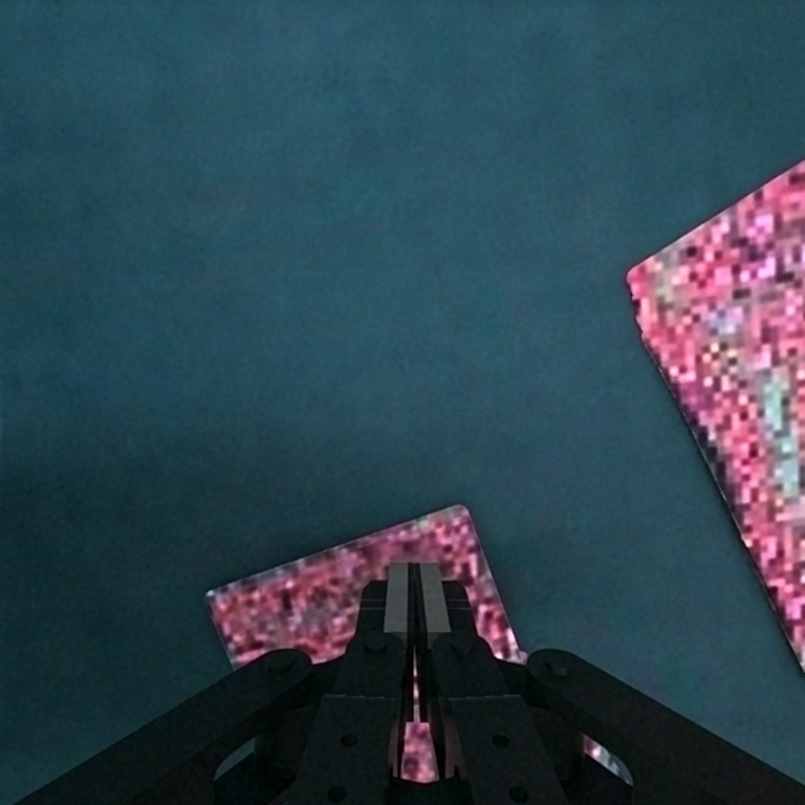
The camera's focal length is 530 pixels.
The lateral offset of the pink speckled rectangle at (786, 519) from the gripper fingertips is 11.1 cm to the right.
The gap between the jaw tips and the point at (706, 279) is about 12.2 cm.
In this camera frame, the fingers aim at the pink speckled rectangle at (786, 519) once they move up.
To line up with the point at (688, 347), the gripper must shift right.
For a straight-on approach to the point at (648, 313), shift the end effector 6.6 cm to the right and 8.0 cm up.
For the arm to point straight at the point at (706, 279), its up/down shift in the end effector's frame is 8.9 cm up.
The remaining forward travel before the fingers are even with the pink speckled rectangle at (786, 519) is 1.5 cm.
